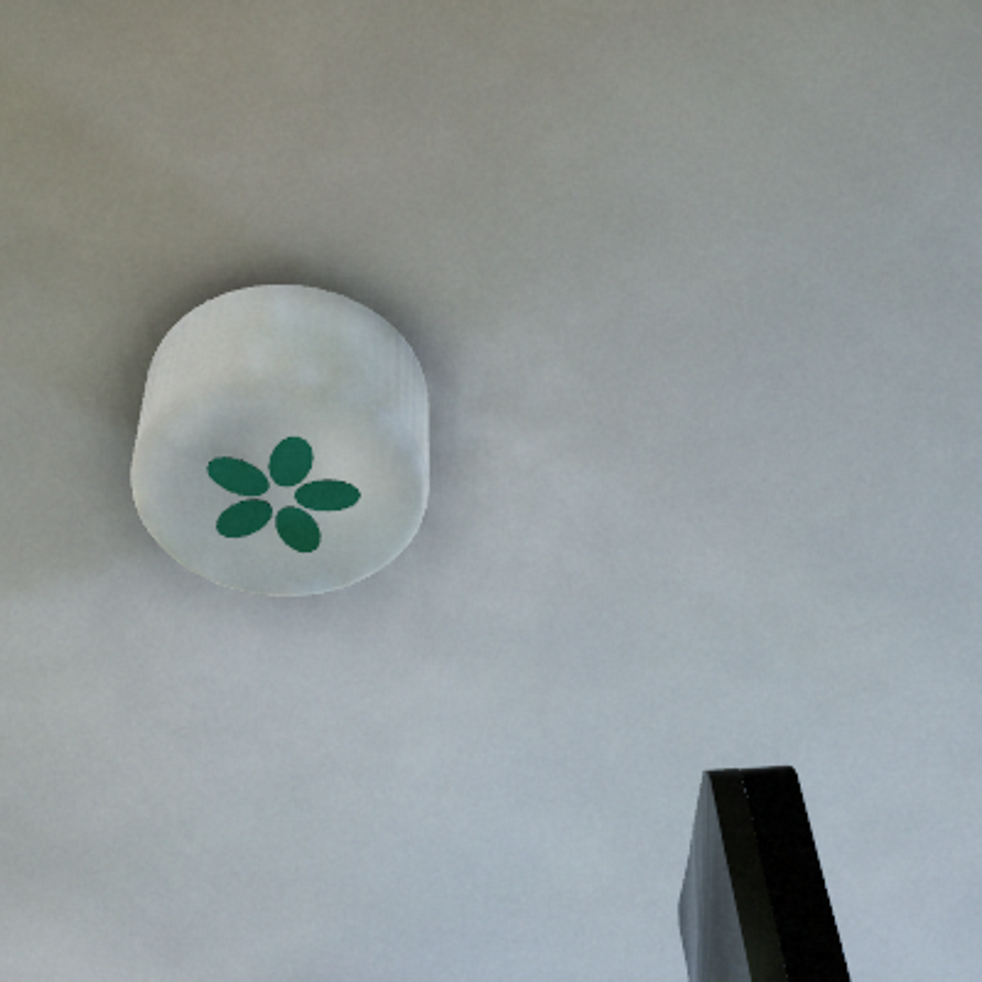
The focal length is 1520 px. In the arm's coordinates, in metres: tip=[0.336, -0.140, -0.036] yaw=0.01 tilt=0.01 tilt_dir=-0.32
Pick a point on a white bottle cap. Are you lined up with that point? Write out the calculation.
White bottle cap: pixel (300, 452)
Going straight down, the gripper lands at: (308, 520)
Gap right in the image ~ 0.000 m
Gap up in the image ~ 0.008 m
Image right, in the arm's axes = (cos(yaw), sin(yaw)) = (cos(0.01), sin(0.01)) = (1.000, 0.010)
Image up, in the arm's axes = (-sin(yaw), cos(yaw)) = (-0.010, 1.000)
Move = gap right * image right + gap up * image up = 0.000 * (1.000, 0.010) + 0.008 * (-0.010, 1.000) = (0.000, 0.008) m
Goal = tip + move = (0.336, -0.140) + (0.000, 0.008) = (0.336, -0.132) m
Length of the move = sqrt(0.000**2 + 0.008**2) = 0.008 m
Lined up (within 0.02 m)? 0.008 < 0.02, so yes
